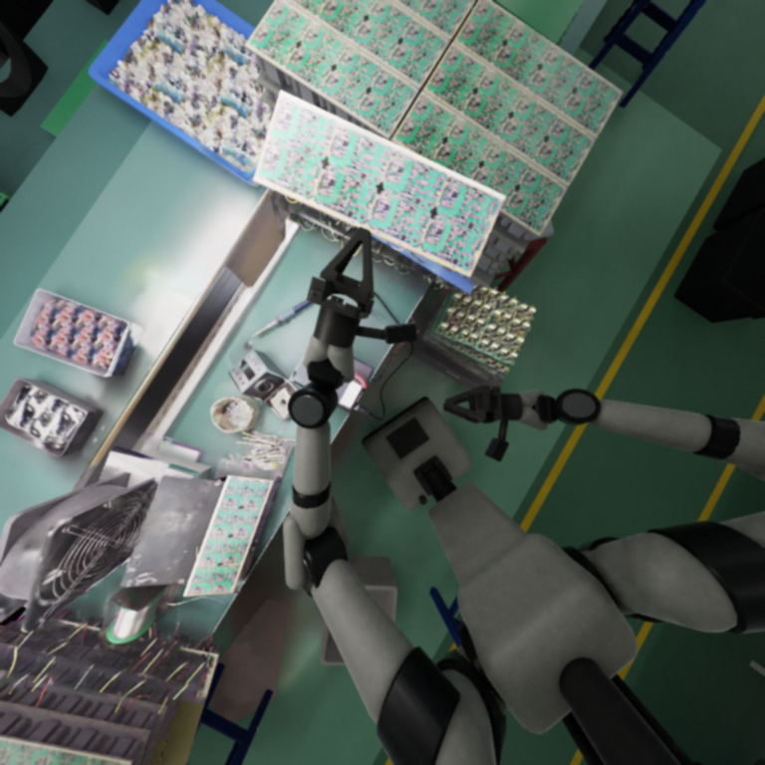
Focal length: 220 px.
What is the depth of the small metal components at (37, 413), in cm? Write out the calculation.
Actual size ≈ 13.4 cm
Opposite edges: (14, 401), (74, 432)
Size in the image = √((74 - 14)² + (432 - 401)²) = 68 px
Depth = focal length × actual size / size in the image = 220 × 13.4 / 68 = 43.4 cm
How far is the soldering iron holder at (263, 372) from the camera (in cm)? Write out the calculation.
Actual size ≈ 9.4 cm
Opposite edges: (254, 398), (281, 372)
Size in the image = √((281 - 254)² + (398 - 372)²) = 37 px
Depth = focal length × actual size / size in the image = 220 × 9.4 / 37 = 55.9 cm
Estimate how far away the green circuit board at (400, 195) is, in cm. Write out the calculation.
Actual size ≈ 29.0 cm
Opposite edges: (266, 135), (488, 234)
Size in the image = √((488 - 266)² + (234 - 135)²) = 243 px
Depth = focal length × actual size / size in the image = 220 × 29.0 / 243 = 26.3 cm
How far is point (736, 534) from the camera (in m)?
0.238
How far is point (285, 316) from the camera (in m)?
0.609
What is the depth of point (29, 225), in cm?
49.0
